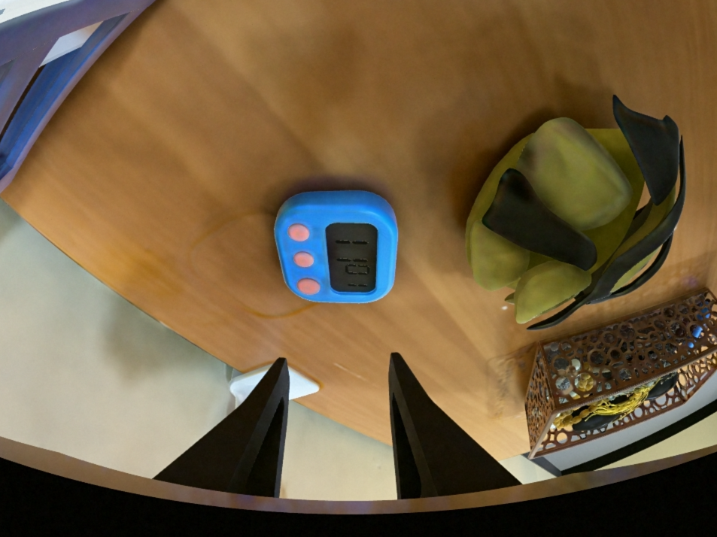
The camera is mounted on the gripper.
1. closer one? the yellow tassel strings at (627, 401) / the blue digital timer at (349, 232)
The blue digital timer.
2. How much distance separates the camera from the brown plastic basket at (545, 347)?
Estimated at 28.3 centimeters.
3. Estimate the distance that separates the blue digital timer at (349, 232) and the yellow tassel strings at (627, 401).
It comes to 36.7 centimeters.
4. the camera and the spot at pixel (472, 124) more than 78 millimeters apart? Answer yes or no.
Yes.
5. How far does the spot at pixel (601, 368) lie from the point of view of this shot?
The spot at pixel (601, 368) sits about 23.7 centimeters away.
